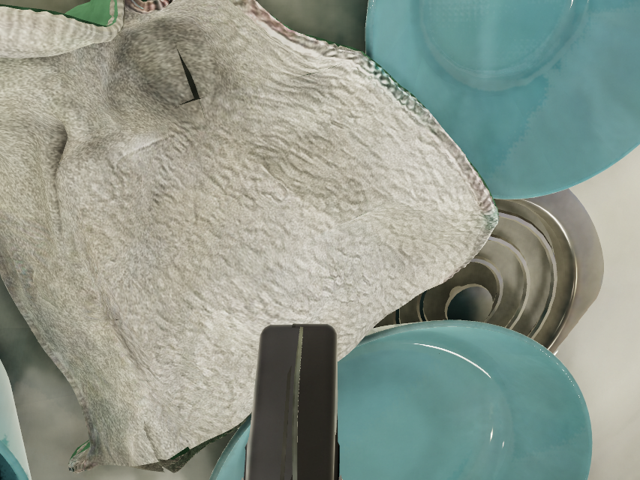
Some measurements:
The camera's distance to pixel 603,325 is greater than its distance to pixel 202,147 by 4.0 in.
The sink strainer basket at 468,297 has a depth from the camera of 11.0 in.
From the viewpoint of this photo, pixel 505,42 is 9.3 in away.
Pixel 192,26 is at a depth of 7.6 in.
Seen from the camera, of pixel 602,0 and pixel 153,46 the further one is pixel 602,0.
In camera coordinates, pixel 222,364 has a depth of 8.1 in.
